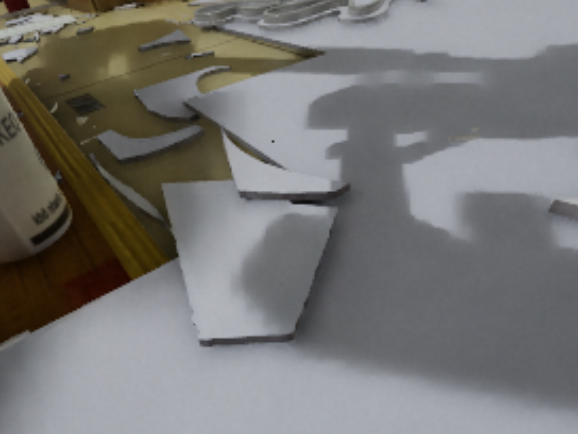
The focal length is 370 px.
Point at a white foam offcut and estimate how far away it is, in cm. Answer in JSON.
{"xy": [262, 264], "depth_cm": 14.9}
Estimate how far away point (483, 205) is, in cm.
16.9
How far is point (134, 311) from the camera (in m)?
0.15
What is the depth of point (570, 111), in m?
0.22
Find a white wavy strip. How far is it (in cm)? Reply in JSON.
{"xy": [273, 9], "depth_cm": 45.8}
